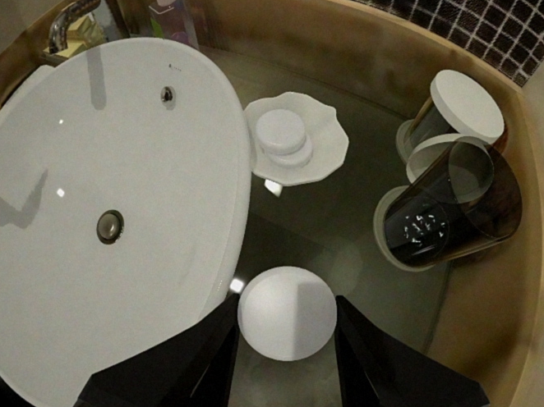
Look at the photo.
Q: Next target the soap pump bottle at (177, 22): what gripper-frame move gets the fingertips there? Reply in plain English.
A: Move the gripper 0.137 metres left, 0.200 metres up and 0.196 metres forward.
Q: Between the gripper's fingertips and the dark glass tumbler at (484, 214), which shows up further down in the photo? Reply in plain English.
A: The gripper's fingertips are further down in the photo.
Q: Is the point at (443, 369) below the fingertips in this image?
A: Yes.
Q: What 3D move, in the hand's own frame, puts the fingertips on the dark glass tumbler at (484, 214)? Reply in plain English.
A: 0.153 metres right, 0.015 metres up and 0.055 metres forward, relative to the hand.
